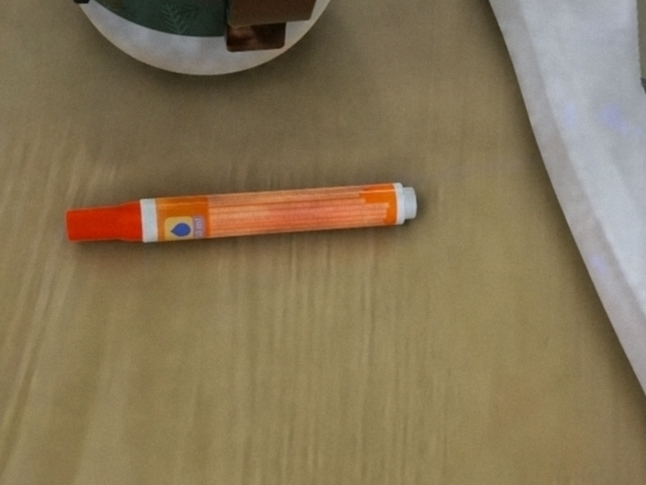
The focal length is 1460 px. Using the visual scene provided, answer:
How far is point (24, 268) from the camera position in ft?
1.78

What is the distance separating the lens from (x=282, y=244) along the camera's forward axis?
0.56 meters

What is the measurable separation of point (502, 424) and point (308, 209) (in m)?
0.11

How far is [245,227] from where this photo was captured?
0.55 m

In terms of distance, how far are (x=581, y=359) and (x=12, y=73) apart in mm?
253

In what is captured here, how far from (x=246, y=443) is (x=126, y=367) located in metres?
0.05

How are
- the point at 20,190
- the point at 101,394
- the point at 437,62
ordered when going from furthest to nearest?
the point at 437,62, the point at 20,190, the point at 101,394

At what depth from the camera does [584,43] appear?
573mm

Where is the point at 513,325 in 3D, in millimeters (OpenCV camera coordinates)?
(72, 31, 548)

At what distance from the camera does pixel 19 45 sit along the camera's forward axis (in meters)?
0.60

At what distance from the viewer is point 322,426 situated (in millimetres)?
521

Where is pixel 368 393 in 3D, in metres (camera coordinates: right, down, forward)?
(0.016, 0.055, 0.529)

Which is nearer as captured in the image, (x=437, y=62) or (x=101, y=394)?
(x=101, y=394)

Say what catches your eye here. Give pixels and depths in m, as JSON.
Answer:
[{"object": "orange marker", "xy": [167, 225], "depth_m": 0.543}]

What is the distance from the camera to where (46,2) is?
610 mm

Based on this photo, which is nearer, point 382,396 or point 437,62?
point 382,396

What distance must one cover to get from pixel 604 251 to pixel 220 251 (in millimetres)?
143

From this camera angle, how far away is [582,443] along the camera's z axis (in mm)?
525
